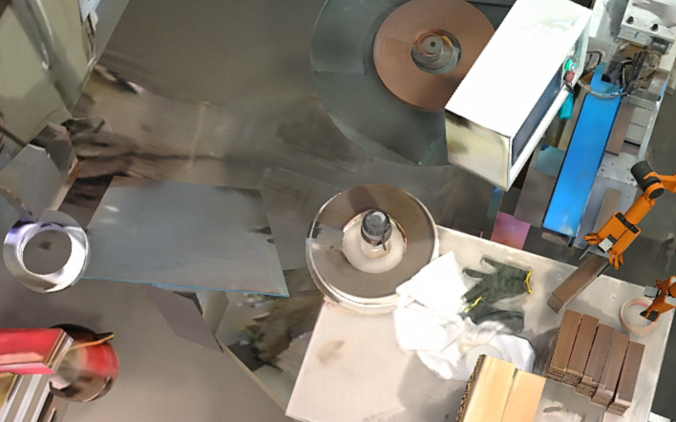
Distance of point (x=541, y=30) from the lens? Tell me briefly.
3.16 meters from the camera.
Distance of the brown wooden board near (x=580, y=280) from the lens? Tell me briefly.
3.41 meters from the camera.
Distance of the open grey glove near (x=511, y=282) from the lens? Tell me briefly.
3.54 meters from the camera.
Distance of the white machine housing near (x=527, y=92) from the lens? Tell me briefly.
3.10 meters from the camera.
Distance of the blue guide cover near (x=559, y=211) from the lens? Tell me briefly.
3.50 meters from the camera.
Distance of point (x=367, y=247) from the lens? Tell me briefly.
3.52 meters from the camera.
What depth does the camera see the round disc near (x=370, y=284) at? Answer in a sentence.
It's 3.54 meters away.
